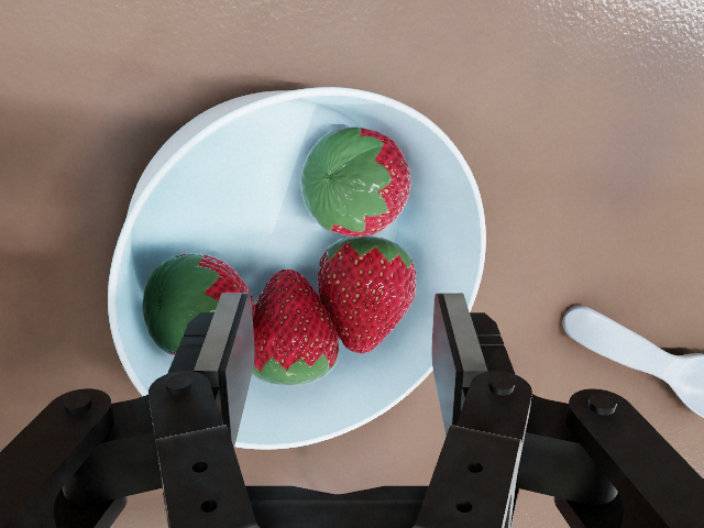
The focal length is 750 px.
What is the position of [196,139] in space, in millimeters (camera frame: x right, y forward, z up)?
(-40, 190, 32)

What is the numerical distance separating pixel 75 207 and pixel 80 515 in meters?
0.116

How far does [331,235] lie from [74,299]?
9.0 cm

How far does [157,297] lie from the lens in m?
0.229

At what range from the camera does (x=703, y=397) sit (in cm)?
40.1

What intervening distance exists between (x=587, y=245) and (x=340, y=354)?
12.9 centimetres

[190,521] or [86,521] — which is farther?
[86,521]

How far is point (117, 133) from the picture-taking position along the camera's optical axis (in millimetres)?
229

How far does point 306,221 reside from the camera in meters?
0.262

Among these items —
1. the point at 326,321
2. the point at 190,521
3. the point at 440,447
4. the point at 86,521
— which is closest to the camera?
the point at 190,521

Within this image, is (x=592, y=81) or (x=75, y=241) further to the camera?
(x=592, y=81)

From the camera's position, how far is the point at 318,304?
254 millimetres

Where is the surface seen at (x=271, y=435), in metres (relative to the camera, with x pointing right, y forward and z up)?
(-0.026, 0.245, -0.056)

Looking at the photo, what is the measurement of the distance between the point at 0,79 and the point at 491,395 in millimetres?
161

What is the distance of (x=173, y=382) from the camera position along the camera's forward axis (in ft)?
0.481

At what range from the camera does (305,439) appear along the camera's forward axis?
0.247m

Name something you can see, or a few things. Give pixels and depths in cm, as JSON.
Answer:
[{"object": "red strawberry", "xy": [359, 281], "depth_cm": 24.5}, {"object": "light blue spoon", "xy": [630, 352], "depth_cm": 34.3}]

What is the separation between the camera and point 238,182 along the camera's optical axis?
0.806ft
